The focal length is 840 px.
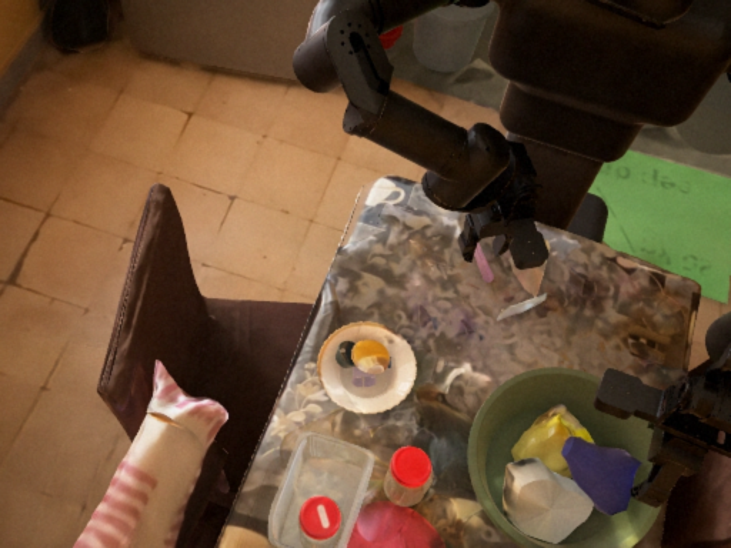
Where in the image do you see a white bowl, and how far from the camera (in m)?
(404, 371), 1.342 m

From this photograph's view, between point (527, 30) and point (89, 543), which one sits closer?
point (89, 543)

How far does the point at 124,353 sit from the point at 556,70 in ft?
2.532

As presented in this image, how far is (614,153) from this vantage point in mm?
1443

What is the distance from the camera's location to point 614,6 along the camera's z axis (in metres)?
1.080

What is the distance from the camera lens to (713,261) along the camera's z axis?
2388 mm

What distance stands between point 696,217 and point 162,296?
5.544ft

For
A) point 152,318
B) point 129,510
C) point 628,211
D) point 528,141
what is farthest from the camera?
point 628,211

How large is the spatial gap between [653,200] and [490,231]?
50.96 inches

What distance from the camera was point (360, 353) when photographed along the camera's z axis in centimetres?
133.8

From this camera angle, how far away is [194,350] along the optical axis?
5.443 ft

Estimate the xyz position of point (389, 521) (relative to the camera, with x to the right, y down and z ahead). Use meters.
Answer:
(0.035, 0.371, 1.263)

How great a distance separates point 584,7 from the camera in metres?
1.163

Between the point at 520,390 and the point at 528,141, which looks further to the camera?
the point at 528,141

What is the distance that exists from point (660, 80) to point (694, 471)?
558 millimetres

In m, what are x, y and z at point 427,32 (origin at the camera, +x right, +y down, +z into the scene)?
(0.185, -0.723, 2.518)

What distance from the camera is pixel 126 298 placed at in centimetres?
129.3

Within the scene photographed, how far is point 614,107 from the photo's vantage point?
4.291ft
